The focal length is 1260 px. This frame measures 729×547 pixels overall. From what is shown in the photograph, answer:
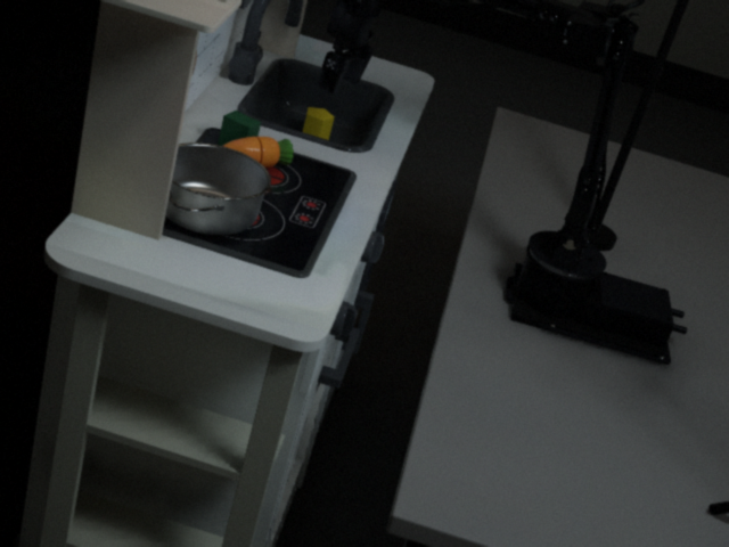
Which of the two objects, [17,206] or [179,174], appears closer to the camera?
[179,174]

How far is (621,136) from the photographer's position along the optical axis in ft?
11.228

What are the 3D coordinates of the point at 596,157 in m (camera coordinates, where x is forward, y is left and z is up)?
(1.501, -0.277, 0.138)

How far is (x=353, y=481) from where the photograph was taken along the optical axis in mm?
1907

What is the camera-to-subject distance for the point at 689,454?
139.9cm

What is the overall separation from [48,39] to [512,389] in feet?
6.036

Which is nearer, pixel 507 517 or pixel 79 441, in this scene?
pixel 507 517

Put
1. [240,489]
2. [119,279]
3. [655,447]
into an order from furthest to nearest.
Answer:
[655,447], [240,489], [119,279]

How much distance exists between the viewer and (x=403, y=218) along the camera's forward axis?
269.0 cm

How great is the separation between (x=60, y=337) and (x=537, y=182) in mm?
846

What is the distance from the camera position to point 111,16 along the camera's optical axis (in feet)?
3.861

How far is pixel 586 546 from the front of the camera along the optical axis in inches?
48.02

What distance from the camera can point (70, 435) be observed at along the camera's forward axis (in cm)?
131.3

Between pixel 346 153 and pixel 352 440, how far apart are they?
23.27 inches

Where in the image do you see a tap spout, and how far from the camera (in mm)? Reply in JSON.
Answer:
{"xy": [254, 14], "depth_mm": 1633}

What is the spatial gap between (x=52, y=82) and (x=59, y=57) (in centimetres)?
14.7

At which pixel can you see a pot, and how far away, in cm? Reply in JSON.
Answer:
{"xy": [198, 198], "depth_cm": 127.5}

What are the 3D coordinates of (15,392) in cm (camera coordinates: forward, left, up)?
(188.0, 52.3, -17.8)

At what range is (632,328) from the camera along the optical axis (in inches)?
61.48
